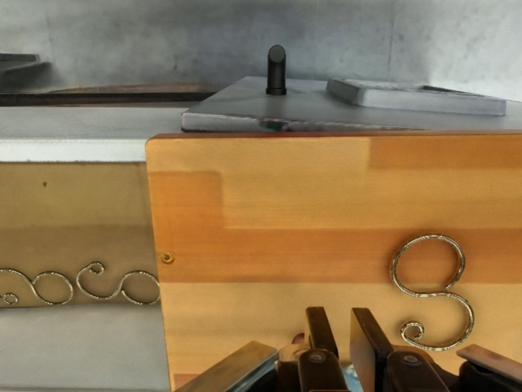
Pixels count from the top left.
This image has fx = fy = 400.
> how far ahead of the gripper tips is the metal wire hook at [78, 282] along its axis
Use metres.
0.162 m
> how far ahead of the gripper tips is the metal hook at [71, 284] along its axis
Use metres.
0.162 m
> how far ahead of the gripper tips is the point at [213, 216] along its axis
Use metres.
0.040 m
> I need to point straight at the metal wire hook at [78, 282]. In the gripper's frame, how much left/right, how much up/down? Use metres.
Left 0.186 m / down 0.041 m
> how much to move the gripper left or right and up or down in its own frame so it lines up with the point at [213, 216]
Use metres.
Left 0.055 m / up 0.038 m
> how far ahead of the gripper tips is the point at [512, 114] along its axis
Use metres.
0.152 m
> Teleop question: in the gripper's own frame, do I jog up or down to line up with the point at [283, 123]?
Up
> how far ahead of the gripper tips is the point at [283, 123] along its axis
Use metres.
0.044 m
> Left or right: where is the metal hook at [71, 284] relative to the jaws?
Left
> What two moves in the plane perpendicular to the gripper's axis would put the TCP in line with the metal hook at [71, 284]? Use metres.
Left 0.192 m / down 0.043 m
